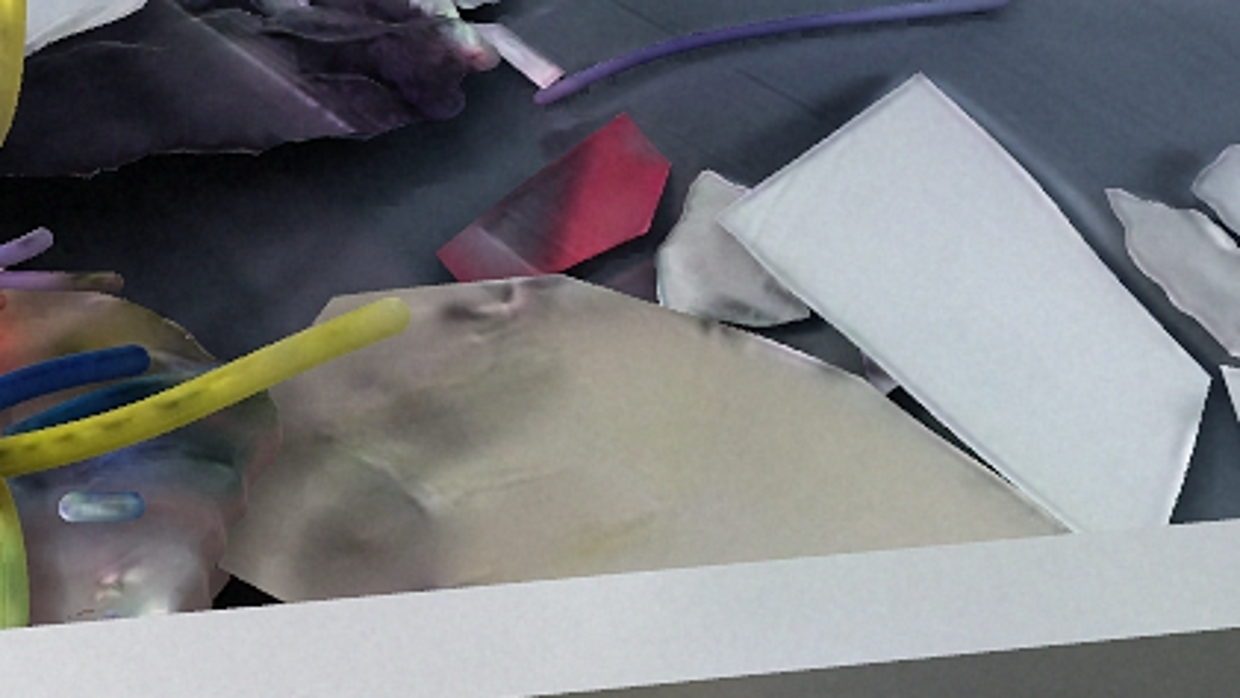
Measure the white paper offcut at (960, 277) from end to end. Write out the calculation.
Physical size ~ 18.2 cm
Edges: (816, 144), (1182, 482)
Size in pixels = sqrt((1182 - 816)**2 + (482 - 144)**2) = 498 px
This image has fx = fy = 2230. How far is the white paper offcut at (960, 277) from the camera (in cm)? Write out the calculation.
Depth = focal length * physical size / size in pixels = 2230 * 18.2 / 498 = 81.5 cm
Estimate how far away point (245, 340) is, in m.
0.75
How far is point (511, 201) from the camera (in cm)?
78.2
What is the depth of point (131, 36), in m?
0.76
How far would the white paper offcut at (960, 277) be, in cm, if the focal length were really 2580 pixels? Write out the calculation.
Depth = focal length * physical size / size in pixels = 2580 * 18.2 / 498 = 94.3 cm
